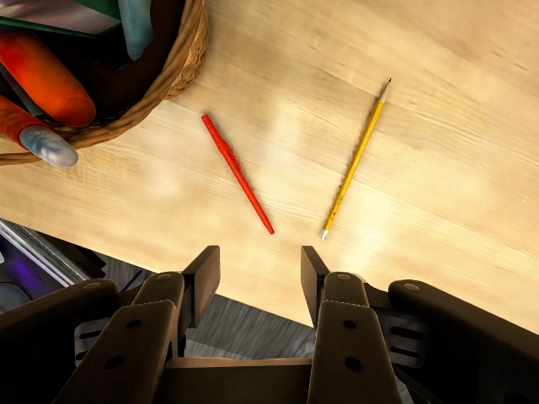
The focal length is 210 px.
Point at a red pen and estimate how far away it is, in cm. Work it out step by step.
Position in the image: (232, 167)
Edge pixels: (225, 151), (273, 233)
Size in pixels = √((273 - 225)² + (233 - 151)²) = 95 px
True size ≈ 11.1 cm
Distance = focal length · true size / size in pixels = 210 · 11.1 / 95 = 24.5 cm
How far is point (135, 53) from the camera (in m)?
0.12
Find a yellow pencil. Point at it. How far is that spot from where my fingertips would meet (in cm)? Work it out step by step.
Where the fingertips would meet: at (259, 263), depth ≈ 11.7 cm
Yellow pencil: at (371, 119), depth ≈ 20.2 cm
Ahead = object depth - fingertip depth = 20.2 - 11.7 = 8.5 cm
Right of the fingertips ≈ 10.3 cm
Down from the fingertips ≈ -11.2 cm
Total distance = √(ahead² + right² + down²) = √(8.5² + 10.3² + (-11.2)²) = 17.4 cm
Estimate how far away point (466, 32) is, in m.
0.18
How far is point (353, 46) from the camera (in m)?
0.18
